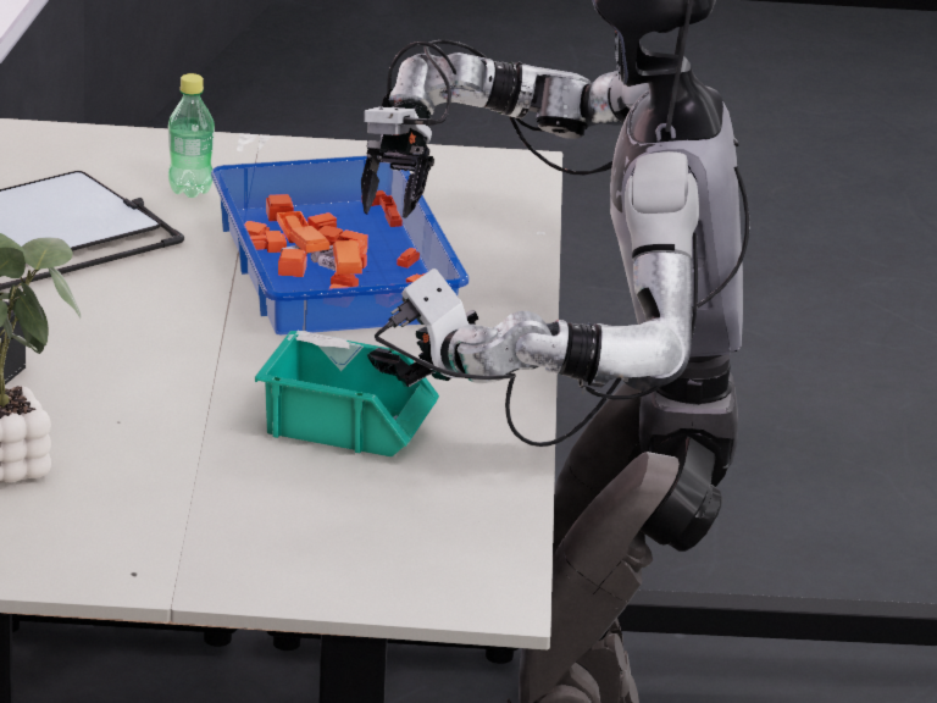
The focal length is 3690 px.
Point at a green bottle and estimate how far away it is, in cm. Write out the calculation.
Position in the image: (195, 180)
Edge pixels: (191, 94), (191, 197)
Apparent size = 197 - 94 = 103 px
Actual size: about 13.7 cm
Depth = focal length * actual size / apparent size = 3690 * 13.7 / 103 = 490.8 cm
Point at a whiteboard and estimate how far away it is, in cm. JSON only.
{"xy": [26, 220], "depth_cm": 464.6}
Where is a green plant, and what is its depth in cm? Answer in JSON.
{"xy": [22, 409], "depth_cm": 405.1}
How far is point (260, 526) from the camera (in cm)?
401.7
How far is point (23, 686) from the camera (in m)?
5.124
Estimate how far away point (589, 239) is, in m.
6.461
